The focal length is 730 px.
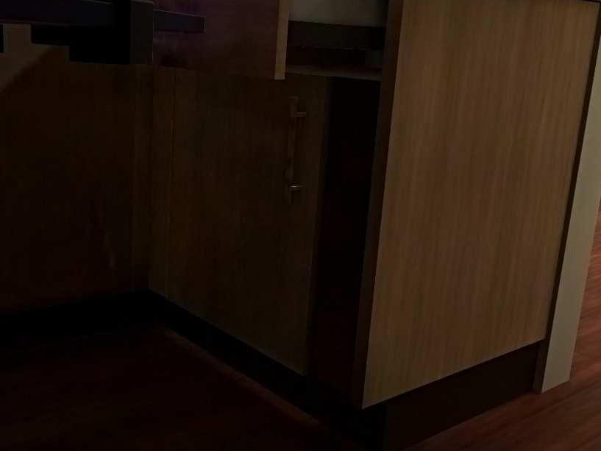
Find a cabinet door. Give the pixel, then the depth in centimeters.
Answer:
[223,144], 152.9 centimeters

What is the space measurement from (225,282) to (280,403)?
0.29 m

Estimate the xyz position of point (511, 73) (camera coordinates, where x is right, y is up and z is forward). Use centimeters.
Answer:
(39.2, 28.3, 139.3)

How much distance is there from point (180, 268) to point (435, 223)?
0.65 meters

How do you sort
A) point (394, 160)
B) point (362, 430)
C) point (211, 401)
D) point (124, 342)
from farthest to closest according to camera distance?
1. point (124, 342)
2. point (211, 401)
3. point (362, 430)
4. point (394, 160)

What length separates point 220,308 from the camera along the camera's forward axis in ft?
5.26

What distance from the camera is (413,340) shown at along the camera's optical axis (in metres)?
1.38

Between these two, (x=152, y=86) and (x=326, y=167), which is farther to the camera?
(x=152, y=86)

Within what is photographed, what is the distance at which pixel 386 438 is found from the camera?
1.41 m

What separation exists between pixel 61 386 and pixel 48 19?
1143 mm

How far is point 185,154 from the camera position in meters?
1.64

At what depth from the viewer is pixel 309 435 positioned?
1.47 metres

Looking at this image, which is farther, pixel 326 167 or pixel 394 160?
pixel 326 167

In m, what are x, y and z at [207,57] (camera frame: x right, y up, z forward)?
(-0.151, 0.272, 1.164)

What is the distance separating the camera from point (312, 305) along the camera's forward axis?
1396 millimetres

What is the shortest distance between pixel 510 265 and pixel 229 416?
2.179 feet

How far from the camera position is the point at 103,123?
1.64 m

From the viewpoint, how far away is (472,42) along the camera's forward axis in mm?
1290
